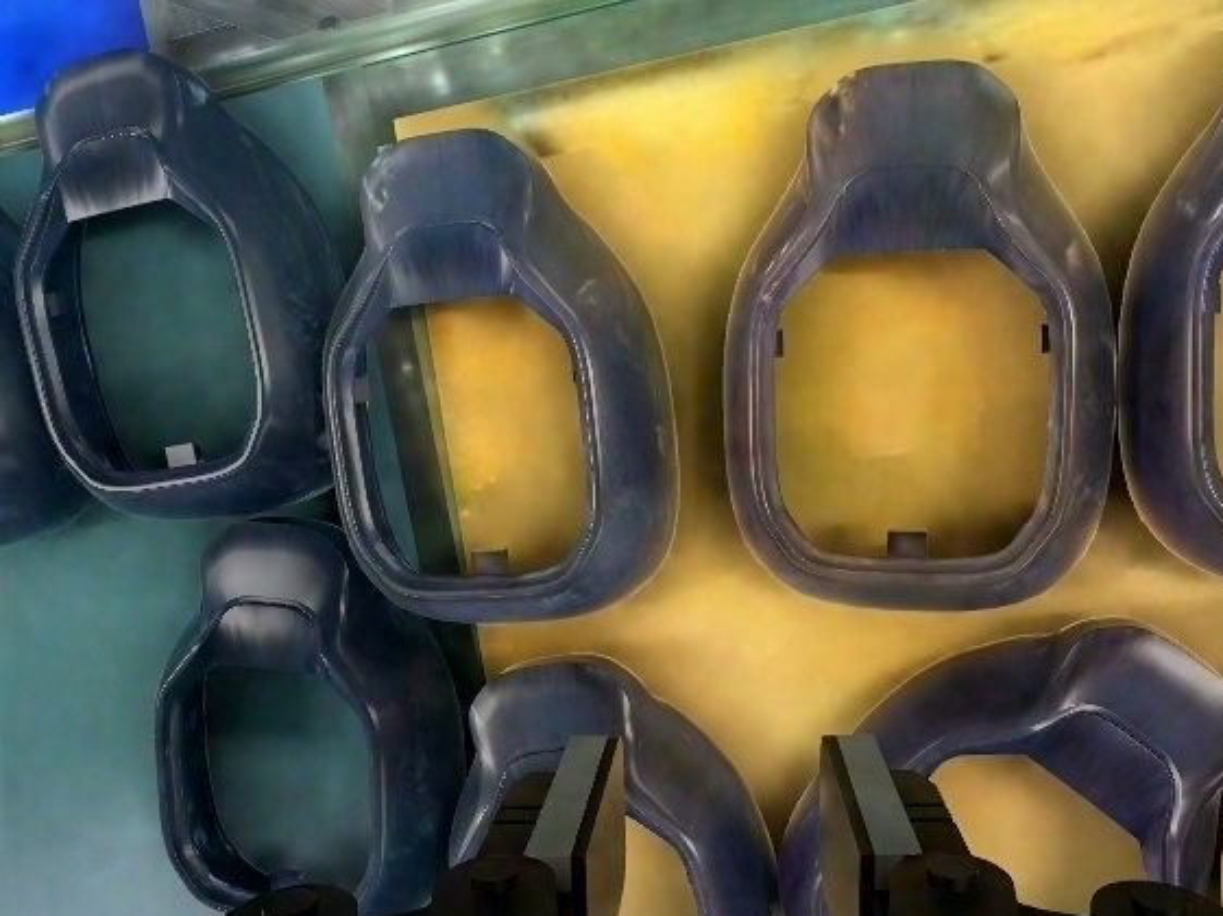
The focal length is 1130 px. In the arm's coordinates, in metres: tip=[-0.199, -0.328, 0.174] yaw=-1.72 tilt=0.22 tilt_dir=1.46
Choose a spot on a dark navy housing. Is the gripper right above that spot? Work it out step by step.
Dark navy housing: pixel (286, 284)
Spot straight below the gripper: (832, 597)
Offset right in the image: about -0.139 m
Offset up in the image: about 0.072 m
Image right, in the arm's axes = (cos(yaw), sin(yaw)) = (cos(-1.72), sin(-1.72)) = (-0.149, -0.989)
Image up, in the arm's axes = (-sin(yaw), cos(yaw)) = (0.989, -0.149)
Move = offset right * image right + offset up * image up = -0.139 * (-0.149, -0.989) + 0.072 * (0.989, -0.149) = (0.092, 0.127) m
Target = tip + move = (-0.199, -0.328) + (0.092, 0.127) = (-0.107, -0.201) m
Length of the move = sqrt(0.092^2 + 0.127^2) = 0.157 m
Lined up (within 0.02 m)? 0.157 >= 0.02, so no
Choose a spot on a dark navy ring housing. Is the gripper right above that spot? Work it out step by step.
Dark navy ring housing: pixel (958, 131)
Spot straight below the gripper: (832, 597)
Offset right in the image: about 0.025 m
Offset up in the image: about 0.101 m
Image right, in the arm's axes = (cos(yaw), sin(yaw)) = (cos(-1.72), sin(-1.72)) = (-0.149, -0.989)
Image up, in the arm's axes = (-sin(yaw), cos(yaw)) = (0.989, -0.149)
Move = offset right * image right + offset up * image up = 0.025 * (-0.149, -0.989) + 0.101 * (0.989, -0.149) = (0.096, -0.040) m
Target = tip + move = (-0.199, -0.328) + (0.096, -0.040) = (-0.103, -0.368) m
Length of the move = sqrt(0.096^2 + (-0.040)^2) = 0.104 m
Lined up (within 0.02 m)? 0.104 >= 0.02, so no
